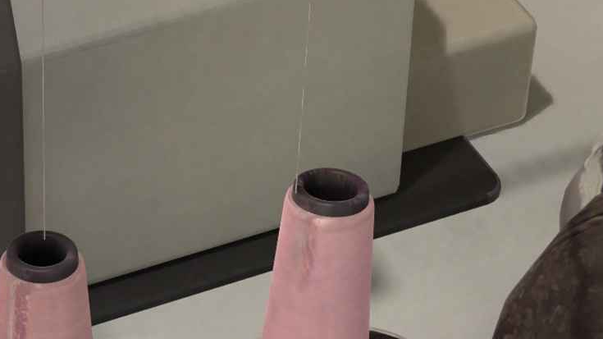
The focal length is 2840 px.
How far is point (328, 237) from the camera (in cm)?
116.9
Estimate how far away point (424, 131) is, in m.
1.548
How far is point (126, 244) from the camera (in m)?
1.443
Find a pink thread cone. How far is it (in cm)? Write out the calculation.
Location: (330, 326)
Edge pixels: (271, 278), (370, 282)
Span in pixels = sqrt((370 - 271)^2 + (282 - 278)^2) = 99 px
Physical span ≈ 4.2 cm
Distance from the camera = focal length * physical span / span in pixels = 2840 * 4.2 / 99 = 120.5 cm
